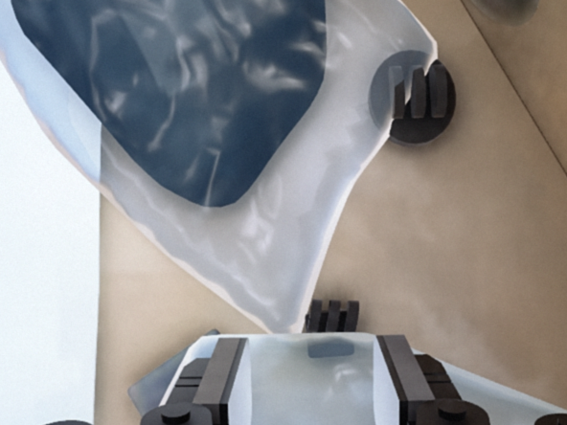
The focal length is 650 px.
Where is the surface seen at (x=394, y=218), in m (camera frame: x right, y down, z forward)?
(0.034, 0.002, 0.203)

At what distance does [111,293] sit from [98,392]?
0.031 m

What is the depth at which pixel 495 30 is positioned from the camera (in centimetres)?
19.4

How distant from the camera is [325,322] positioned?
0.193 meters

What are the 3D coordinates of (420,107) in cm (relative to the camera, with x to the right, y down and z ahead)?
(3.9, -3.0, 18.5)

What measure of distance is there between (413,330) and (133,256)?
9.0 centimetres

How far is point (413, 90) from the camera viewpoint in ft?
0.615

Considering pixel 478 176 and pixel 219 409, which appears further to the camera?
pixel 478 176

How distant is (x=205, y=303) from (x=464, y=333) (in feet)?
0.266

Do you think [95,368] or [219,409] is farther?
[95,368]

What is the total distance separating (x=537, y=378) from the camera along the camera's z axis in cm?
19.9

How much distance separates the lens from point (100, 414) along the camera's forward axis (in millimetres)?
203

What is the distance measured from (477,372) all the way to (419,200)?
0.184 feet

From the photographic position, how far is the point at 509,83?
0.204 metres

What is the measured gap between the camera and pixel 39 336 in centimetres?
20.2

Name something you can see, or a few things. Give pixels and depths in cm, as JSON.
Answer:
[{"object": "round black knob", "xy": [428, 123], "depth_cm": 19.3}]

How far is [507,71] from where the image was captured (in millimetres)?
202

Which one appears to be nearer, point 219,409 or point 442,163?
point 219,409
